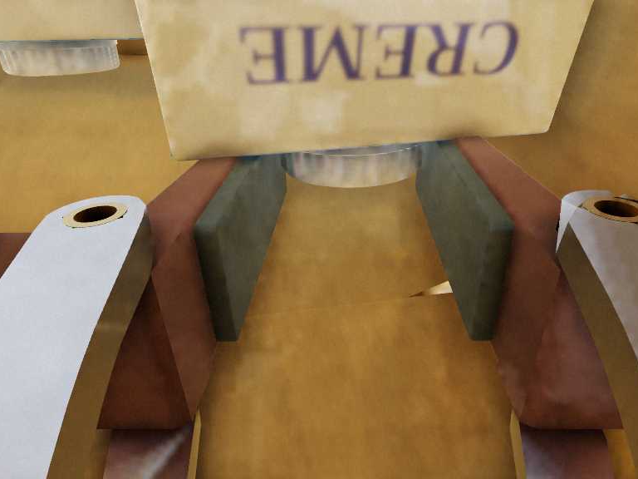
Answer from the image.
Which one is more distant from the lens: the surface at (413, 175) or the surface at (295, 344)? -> The surface at (413, 175)
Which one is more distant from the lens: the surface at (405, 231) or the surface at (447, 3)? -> The surface at (405, 231)
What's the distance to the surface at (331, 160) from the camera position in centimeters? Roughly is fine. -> 9 centimetres
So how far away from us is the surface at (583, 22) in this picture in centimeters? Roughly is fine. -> 7 centimetres
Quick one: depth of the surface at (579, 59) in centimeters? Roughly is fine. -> 9 centimetres
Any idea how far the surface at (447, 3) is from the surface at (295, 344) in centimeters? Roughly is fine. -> 6 centimetres
